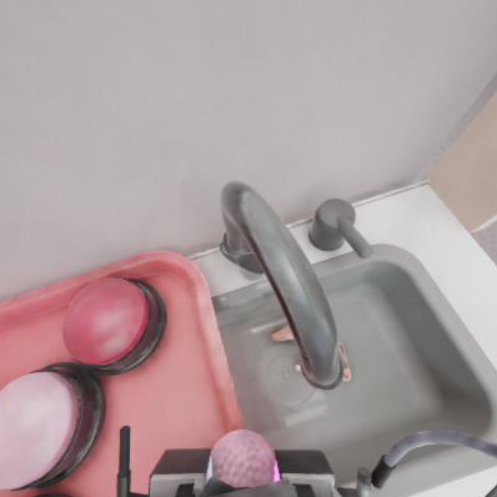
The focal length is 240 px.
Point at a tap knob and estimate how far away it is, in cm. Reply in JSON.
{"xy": [332, 236], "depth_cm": 21.9}
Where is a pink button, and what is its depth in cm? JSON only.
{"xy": [44, 431], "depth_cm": 16.7}
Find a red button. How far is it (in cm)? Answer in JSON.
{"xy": [131, 327], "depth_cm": 19.2}
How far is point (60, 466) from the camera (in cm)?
17.1
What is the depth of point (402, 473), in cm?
16.9
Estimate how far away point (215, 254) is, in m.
0.258
